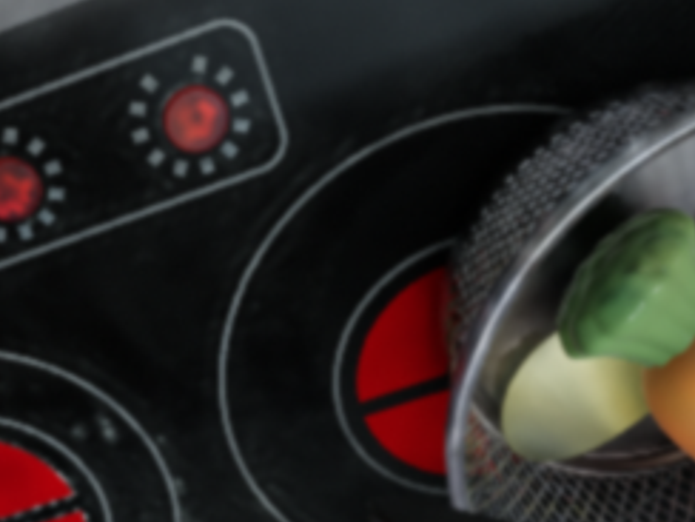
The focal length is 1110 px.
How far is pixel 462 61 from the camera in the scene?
0.210 m

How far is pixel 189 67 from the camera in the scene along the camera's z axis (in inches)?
7.87

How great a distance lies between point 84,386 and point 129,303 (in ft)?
0.067

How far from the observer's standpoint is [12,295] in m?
0.209

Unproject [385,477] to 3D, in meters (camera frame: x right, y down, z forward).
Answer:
(0.008, 0.047, 0.241)

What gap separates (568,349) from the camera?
21.2 cm

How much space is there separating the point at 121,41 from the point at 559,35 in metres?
0.078

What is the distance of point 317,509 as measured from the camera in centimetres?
24.1

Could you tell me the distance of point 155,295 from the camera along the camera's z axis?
0.704ft

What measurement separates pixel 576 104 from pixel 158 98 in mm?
77

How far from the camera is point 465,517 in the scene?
98 millimetres

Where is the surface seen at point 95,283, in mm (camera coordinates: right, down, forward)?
(-49, 4, 211)

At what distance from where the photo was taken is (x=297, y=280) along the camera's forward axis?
22.0 cm

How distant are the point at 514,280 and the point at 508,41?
0.060 m
